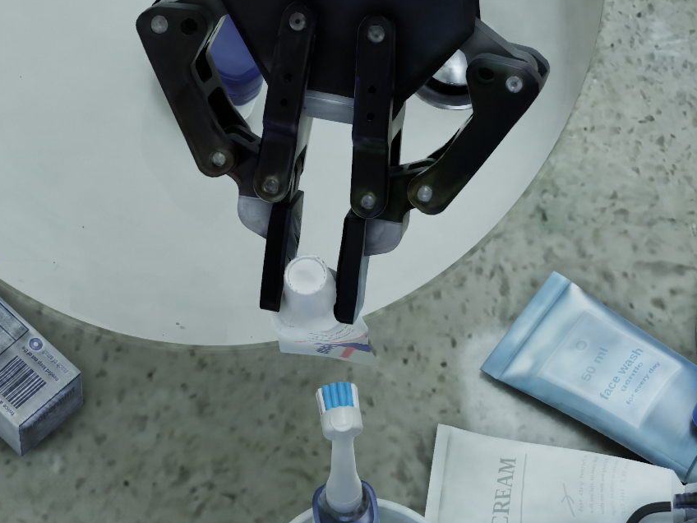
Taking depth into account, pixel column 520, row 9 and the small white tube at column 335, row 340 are 1.5 feet apart.
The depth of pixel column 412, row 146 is 4.5 feet.
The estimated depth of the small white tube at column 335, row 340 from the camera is 3.2 feet.
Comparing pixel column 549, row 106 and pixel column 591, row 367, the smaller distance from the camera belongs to pixel column 591, row 367.
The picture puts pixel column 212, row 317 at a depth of 4.2 feet.
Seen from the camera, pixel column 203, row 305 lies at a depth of 4.3 feet.
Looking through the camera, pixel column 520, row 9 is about 4.6 feet away.
